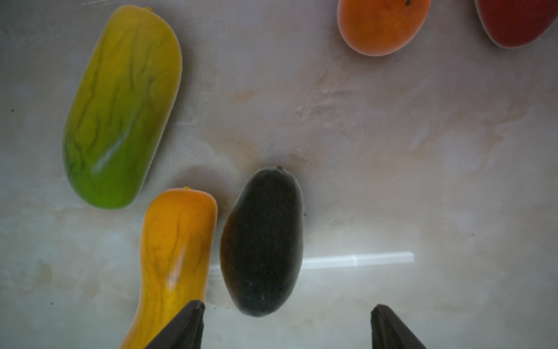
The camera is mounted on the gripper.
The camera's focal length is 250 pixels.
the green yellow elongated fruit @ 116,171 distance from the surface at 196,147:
0.05 m
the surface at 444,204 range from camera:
0.17 m
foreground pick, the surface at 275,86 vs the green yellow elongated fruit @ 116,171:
The green yellow elongated fruit @ 116,171
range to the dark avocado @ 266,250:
0.13 m
